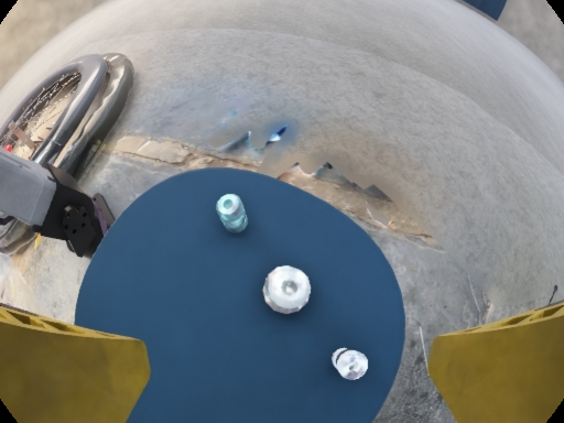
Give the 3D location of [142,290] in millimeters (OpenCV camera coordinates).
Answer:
(-96, 54, 134)

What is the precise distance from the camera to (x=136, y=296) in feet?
0.433

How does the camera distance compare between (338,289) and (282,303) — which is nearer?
(282,303)

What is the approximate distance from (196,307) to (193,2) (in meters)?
1.303

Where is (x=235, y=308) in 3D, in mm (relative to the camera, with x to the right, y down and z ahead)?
(-28, 59, 131)

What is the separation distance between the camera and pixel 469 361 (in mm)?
39

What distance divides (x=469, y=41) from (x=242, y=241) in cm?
148.2

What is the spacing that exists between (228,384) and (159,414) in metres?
0.061

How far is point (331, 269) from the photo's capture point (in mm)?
141

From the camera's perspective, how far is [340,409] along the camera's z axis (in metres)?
0.104

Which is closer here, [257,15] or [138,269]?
[138,269]

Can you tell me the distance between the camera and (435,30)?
2.156ft

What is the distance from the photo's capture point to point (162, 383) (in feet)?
0.356

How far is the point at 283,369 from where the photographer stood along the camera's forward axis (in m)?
0.116

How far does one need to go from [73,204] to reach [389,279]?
30.4 centimetres

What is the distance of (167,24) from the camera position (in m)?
0.633

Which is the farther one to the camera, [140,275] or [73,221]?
[73,221]
